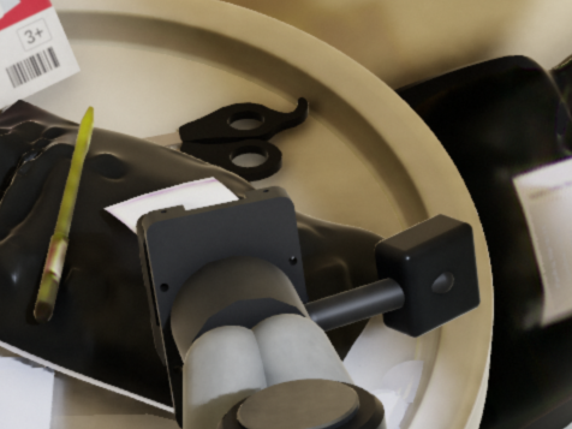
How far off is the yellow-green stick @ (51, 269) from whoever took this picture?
1.16 metres.
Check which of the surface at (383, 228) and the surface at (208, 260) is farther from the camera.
The surface at (383, 228).
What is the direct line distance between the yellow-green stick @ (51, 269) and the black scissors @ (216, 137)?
0.16 metres.
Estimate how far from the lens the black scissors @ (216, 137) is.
1.29 metres.
